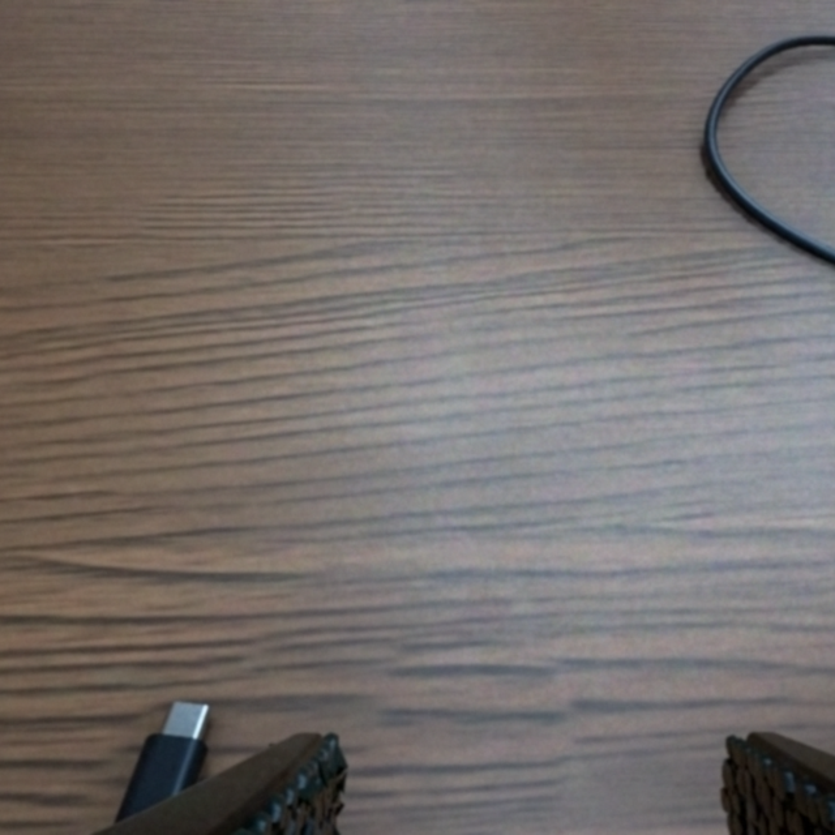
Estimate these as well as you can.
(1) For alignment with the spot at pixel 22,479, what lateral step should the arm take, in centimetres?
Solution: left by 11.4
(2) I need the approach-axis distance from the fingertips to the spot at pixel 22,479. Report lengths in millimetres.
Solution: 133
